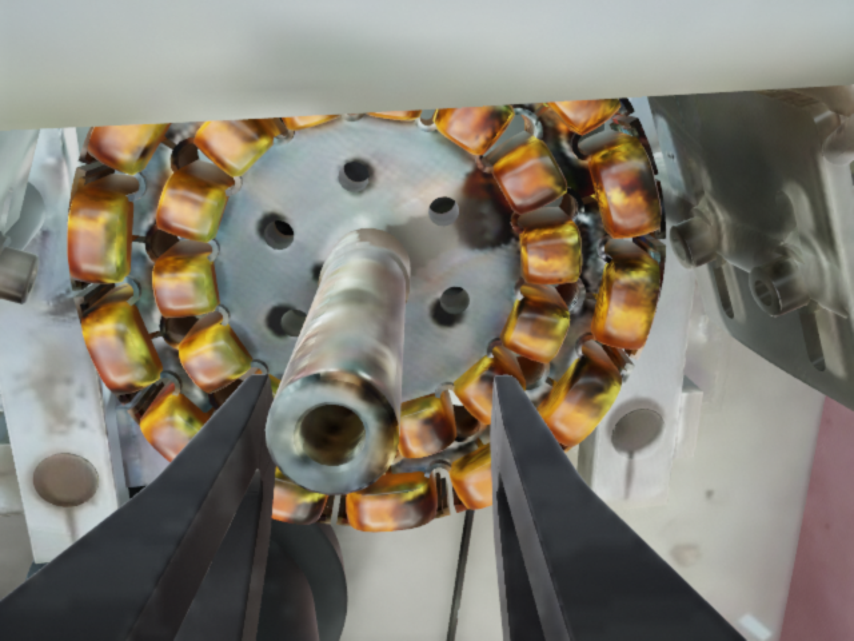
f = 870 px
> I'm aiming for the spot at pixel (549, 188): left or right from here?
right
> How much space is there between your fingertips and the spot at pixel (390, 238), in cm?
5.6 cm
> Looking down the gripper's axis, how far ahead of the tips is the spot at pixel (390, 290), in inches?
0.9 in
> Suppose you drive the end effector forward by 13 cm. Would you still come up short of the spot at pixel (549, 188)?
no
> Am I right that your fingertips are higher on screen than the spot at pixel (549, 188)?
no
